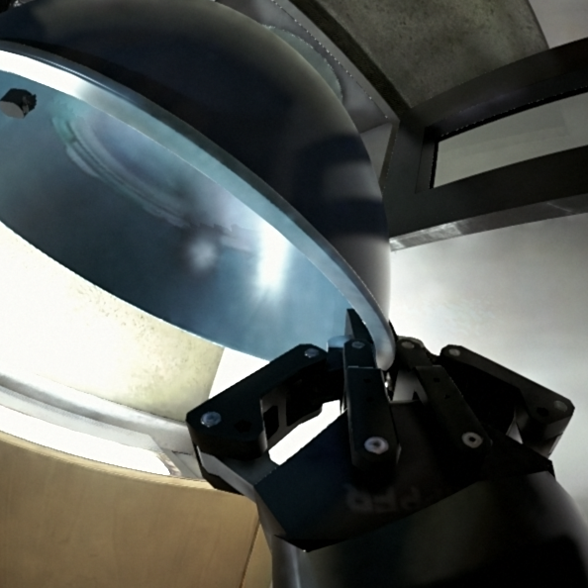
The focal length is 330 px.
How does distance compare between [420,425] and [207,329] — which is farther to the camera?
[207,329]

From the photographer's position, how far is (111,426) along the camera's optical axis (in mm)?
461

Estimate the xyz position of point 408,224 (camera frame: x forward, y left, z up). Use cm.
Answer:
(32.8, -12.0, 7.5)

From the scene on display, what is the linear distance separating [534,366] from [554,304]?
0.206 feet

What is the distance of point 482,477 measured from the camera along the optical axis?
0.207ft

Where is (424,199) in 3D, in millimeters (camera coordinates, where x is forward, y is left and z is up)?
(323, -138, 103)

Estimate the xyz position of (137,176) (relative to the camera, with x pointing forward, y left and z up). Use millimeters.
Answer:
(257, 140, 105)

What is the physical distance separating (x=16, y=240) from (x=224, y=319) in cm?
41.2

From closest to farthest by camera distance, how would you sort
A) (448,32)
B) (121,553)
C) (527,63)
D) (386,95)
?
(121,553) < (527,63) < (448,32) < (386,95)

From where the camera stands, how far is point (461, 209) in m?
0.274

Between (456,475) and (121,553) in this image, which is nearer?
(456,475)

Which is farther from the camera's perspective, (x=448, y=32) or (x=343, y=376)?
(x=448, y=32)

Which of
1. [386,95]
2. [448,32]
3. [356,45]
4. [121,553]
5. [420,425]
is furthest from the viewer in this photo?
[386,95]

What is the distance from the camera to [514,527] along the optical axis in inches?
1.17

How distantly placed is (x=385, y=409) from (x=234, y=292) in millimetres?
232

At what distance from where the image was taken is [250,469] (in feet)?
0.256

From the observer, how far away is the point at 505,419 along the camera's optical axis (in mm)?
102

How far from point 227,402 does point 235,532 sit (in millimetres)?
306

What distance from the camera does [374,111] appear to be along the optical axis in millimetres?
440

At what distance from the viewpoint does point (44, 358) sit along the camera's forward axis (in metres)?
0.415

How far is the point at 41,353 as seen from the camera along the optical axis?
41.2 centimetres

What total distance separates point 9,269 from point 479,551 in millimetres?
601

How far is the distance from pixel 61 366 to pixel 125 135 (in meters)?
0.401
